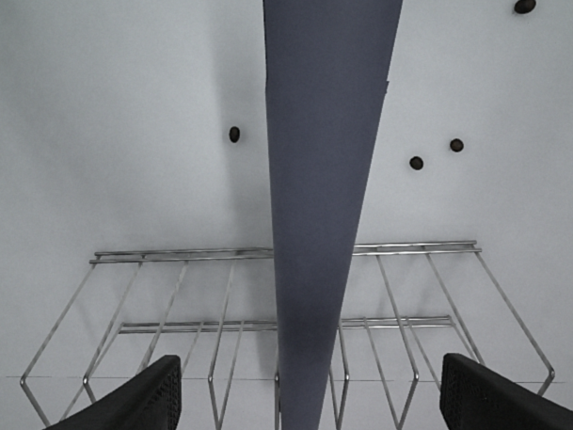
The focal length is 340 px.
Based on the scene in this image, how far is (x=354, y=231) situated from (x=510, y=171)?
0.622ft

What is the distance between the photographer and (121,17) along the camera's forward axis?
19.1 cm

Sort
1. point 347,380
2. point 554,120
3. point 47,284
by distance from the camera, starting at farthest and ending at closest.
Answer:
point 47,284
point 554,120
point 347,380

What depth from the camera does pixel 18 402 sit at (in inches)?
15.21

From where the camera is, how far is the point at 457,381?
0.345 feet

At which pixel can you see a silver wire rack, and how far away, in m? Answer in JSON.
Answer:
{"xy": [191, 258], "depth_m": 0.261}

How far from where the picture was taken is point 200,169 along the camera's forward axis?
0.237m

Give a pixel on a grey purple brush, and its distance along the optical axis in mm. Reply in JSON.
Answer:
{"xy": [313, 51], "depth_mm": 65}

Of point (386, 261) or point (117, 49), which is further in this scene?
point (386, 261)

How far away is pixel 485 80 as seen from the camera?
204 millimetres

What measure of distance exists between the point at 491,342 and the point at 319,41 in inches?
13.87

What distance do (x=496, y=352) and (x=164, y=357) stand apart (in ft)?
1.096

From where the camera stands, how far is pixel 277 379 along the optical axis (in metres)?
0.185

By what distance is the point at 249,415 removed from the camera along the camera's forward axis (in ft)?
1.280

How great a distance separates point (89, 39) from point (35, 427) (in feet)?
1.510

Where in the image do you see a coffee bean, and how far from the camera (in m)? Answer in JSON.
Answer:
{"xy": [519, 6], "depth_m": 0.180}

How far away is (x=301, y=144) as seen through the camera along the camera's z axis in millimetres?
79

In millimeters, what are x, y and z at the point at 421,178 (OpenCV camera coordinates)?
(94, -26, 237)

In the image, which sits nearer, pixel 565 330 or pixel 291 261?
pixel 291 261

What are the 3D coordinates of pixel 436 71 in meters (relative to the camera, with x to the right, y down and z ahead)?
(0.089, -0.086, 0.202)
